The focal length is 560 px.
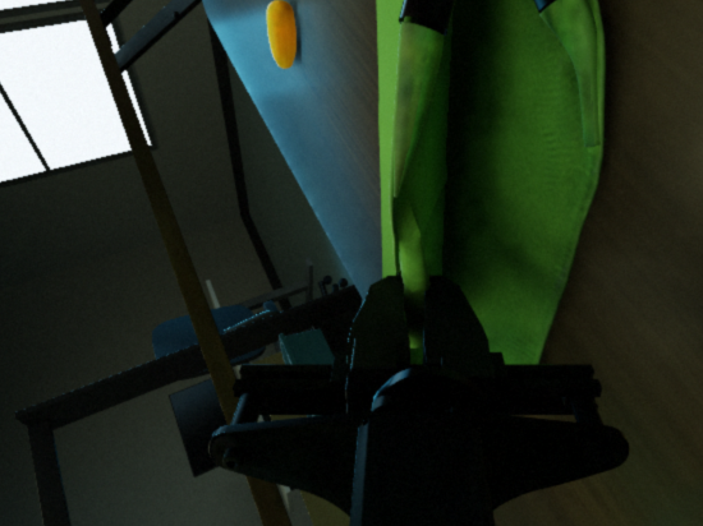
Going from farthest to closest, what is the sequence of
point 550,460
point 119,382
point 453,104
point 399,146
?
point 119,382 > point 453,104 > point 399,146 > point 550,460

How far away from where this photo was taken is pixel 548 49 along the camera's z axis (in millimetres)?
161

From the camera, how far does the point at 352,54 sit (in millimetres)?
306

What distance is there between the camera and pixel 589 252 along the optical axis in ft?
0.58

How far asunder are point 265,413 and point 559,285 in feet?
0.36

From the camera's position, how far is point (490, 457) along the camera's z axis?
0.442 feet

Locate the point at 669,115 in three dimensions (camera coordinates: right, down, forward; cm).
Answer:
(8.0, -3.7, 13.3)

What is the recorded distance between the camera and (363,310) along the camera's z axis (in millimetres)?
167

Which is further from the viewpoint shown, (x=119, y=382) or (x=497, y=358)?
(x=119, y=382)

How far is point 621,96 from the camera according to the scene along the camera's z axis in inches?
5.68

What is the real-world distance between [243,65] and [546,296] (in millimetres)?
463

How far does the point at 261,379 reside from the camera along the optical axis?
15.5cm

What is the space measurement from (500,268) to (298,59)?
0.802 ft

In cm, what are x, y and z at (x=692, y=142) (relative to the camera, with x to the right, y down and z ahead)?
(8.4, -3.0, 12.9)

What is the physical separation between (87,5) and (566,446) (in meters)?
0.63

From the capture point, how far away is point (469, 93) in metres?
0.21

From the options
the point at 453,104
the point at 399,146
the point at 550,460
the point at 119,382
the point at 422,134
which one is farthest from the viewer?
the point at 119,382

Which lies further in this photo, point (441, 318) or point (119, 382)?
point (119, 382)

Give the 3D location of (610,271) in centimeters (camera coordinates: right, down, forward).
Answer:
(8.3, 0.3, 17.2)

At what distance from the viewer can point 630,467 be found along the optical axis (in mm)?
196

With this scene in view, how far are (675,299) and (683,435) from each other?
0.05m

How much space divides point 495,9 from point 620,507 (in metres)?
0.19

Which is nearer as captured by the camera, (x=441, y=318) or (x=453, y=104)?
(x=441, y=318)
